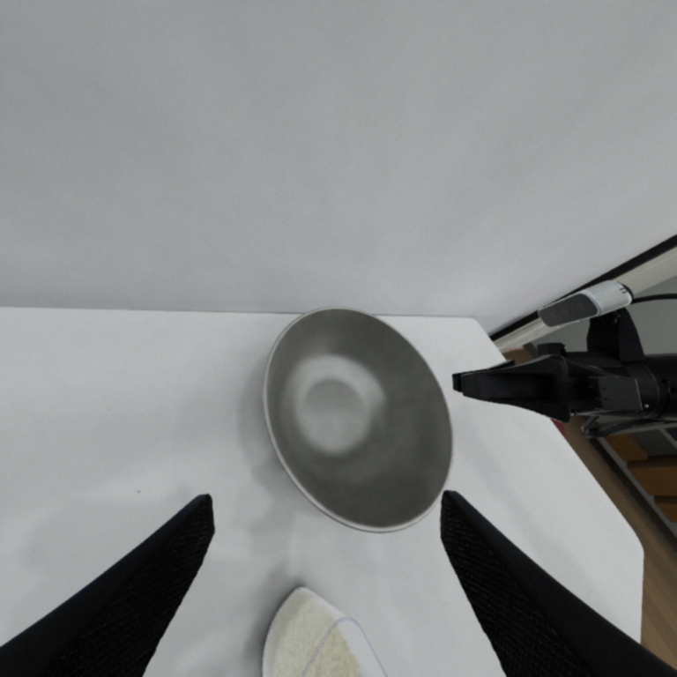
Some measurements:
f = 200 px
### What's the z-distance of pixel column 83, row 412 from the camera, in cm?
approx. 17.3 cm

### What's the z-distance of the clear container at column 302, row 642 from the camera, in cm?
approx. 12.2 cm

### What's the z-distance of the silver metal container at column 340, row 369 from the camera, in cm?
approx. 31.1 cm

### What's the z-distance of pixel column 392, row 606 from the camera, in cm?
approx. 19.6 cm

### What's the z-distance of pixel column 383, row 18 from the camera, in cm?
approx. 12.4 cm

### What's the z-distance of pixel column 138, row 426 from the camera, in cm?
approx. 18.4 cm

